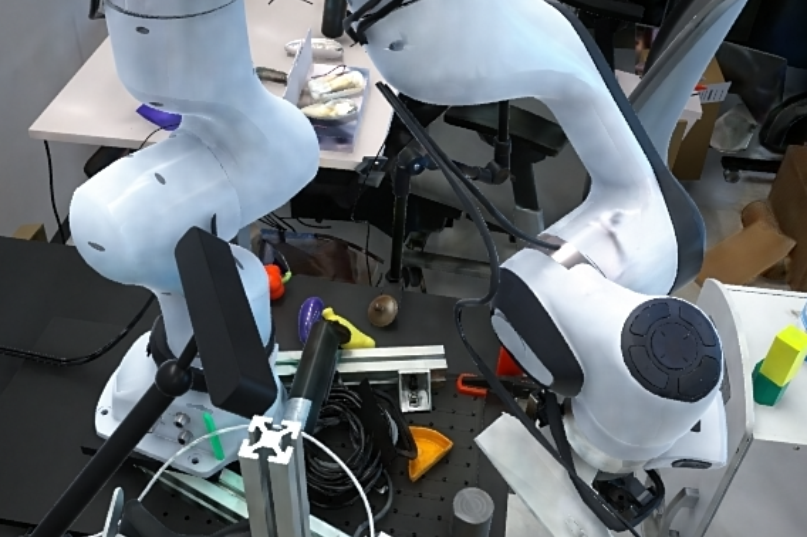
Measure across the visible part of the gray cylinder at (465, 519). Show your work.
Physical size ≈ 4.3 cm
Endpoints: (450, 516), (490, 524)
Apparent size = √((490 − 450)² + (524 − 516)²) = 41 px
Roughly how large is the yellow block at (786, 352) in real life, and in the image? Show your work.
Physical size ≈ 6.6 cm
Endpoints: (772, 380), (799, 329)
Apparent size = √((799 − 772)² + (380 − 329)²) = 58 px
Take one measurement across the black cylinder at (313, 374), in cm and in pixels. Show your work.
Physical size ≈ 4.6 cm
Endpoints: (297, 369), (332, 381)
Apparent size = √((332 − 297)² + (381 − 369)²) = 37 px
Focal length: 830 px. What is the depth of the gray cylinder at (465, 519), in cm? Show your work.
Depth = focal length × physical size ÷ apparent size = 830 × 4.3 ÷ 41 = 87.0 cm
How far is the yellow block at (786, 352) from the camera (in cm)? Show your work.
Depth = focal length × physical size ÷ apparent size = 830 × 6.6 ÷ 58 = 94.4 cm
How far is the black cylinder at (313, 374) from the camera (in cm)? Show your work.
Depth = focal length × physical size ÷ apparent size = 830 × 4.6 ÷ 37 = 103.2 cm
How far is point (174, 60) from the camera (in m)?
0.642
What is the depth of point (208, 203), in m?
0.727
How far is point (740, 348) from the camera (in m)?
0.965
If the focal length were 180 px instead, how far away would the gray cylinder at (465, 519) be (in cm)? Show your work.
Depth = focal length × physical size ÷ apparent size = 180 × 4.3 ÷ 41 = 18.9 cm
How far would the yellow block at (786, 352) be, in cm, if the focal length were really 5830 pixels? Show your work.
Depth = focal length × physical size ÷ apparent size = 5830 × 6.6 ÷ 58 = 663.4 cm
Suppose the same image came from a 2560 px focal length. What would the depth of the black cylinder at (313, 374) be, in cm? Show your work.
Depth = focal length × physical size ÷ apparent size = 2560 × 4.6 ÷ 37 = 318.3 cm
